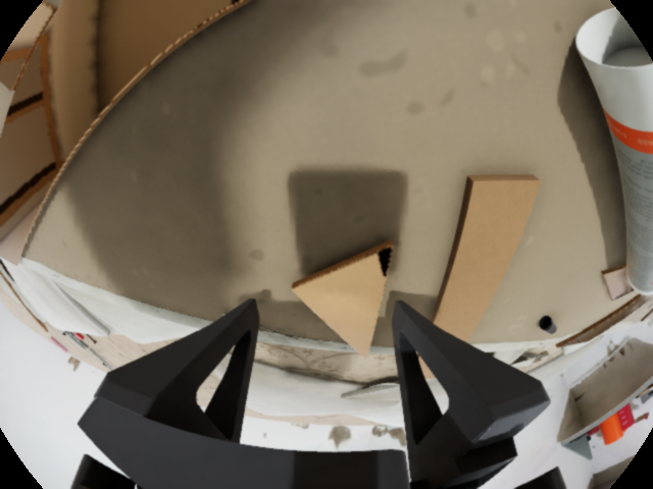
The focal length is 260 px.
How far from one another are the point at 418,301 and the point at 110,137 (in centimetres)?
17.6

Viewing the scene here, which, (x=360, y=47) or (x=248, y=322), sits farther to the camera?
(x=248, y=322)

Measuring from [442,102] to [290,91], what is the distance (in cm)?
5.1

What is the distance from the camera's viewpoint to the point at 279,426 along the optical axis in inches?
24.63

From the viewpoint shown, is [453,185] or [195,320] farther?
[195,320]

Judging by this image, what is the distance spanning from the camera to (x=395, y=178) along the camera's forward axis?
92mm

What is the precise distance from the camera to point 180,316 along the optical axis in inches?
6.11

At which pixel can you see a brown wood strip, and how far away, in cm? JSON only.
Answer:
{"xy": [486, 233], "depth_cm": 9.9}

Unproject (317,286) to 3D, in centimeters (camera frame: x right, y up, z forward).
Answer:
(-0.4, -2.1, 12.4)

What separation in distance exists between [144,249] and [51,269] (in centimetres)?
14.9

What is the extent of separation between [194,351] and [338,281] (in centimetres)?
7.5

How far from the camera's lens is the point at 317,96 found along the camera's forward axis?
0.07 m

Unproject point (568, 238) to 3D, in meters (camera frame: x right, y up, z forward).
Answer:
(0.146, 0.003, 0.107)

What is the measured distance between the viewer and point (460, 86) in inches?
2.64

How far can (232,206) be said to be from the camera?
10.0cm

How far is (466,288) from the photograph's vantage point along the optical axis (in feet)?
0.40

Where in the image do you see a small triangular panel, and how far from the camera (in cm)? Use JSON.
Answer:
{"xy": [352, 282], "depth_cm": 12.2}

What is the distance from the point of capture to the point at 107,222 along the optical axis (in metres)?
0.10

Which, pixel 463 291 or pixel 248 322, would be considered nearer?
pixel 248 322
